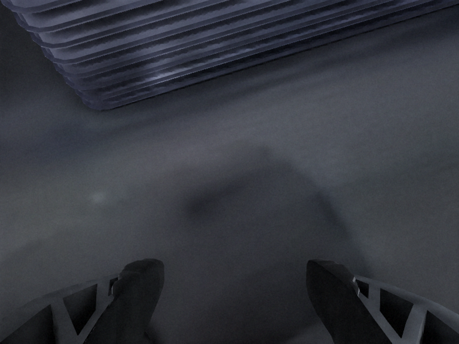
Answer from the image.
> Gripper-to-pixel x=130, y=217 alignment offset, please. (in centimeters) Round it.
Left: 5 cm / up: 0 cm
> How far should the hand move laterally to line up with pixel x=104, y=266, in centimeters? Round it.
Left: 5 cm
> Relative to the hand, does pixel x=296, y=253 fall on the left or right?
Right
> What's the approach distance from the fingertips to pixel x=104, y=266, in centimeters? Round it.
4 cm
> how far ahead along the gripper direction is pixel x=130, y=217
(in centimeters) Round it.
5 cm
